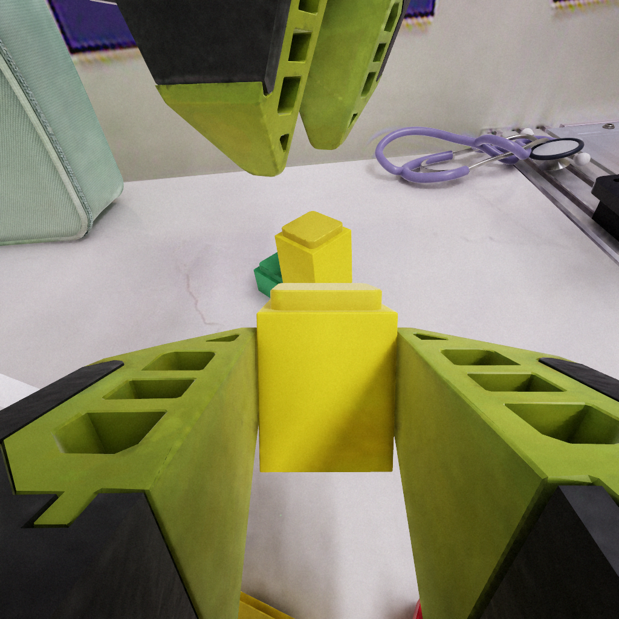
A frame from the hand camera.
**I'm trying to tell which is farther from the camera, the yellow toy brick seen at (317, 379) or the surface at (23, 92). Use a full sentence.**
In this photo, of the yellow toy brick seen at (317, 379) and the surface at (23, 92), the more distant one is the surface at (23, 92).

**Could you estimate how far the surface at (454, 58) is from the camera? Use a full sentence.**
The surface at (454, 58) appears at a camera distance of 0.420 metres.

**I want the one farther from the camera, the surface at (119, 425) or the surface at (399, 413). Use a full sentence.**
Ranking the surface at (119, 425) and the surface at (399, 413) by depth, the farther comes out as the surface at (399, 413).

